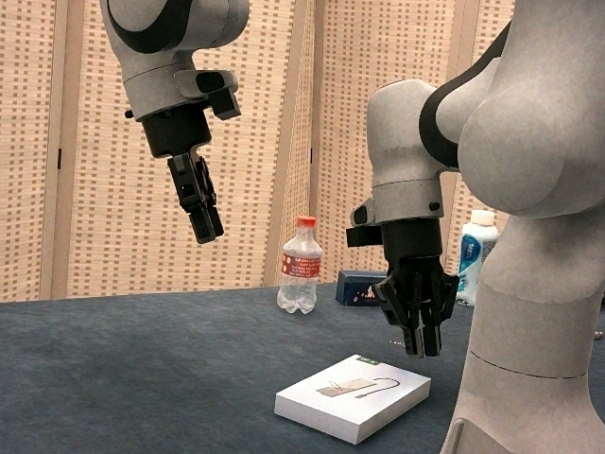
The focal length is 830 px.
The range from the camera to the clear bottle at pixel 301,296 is 4.3 ft.
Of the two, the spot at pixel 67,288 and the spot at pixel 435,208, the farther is the spot at pixel 67,288.
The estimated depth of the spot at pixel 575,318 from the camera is 2.4 ft.
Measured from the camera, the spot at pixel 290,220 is 7.4 ft away.
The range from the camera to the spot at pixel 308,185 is 7.9 ft.
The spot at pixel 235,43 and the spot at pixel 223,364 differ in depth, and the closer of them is the spot at pixel 223,364.
